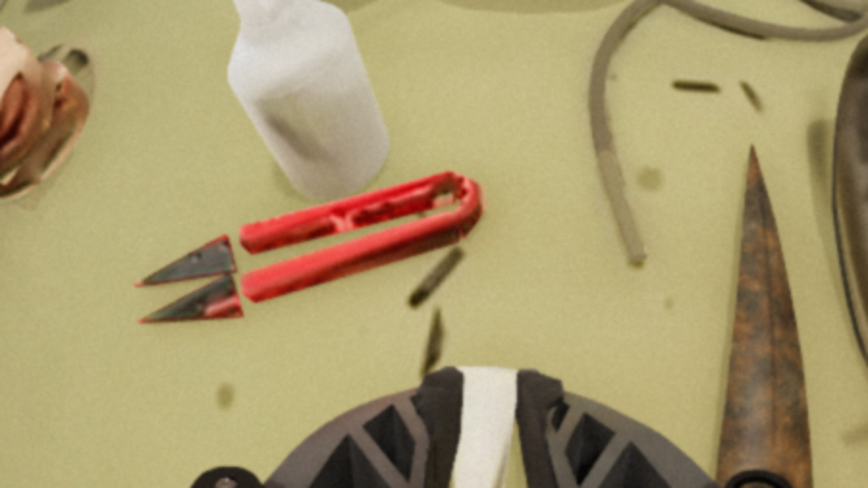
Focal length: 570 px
| remaining stroke from fingertips to the large scissors (millimeters) | 9 |
| tool tip to the red thread snips at (x=278, y=230) (millimeters) | 80 |
| the large scissors lateral side relative to the gripper | right |
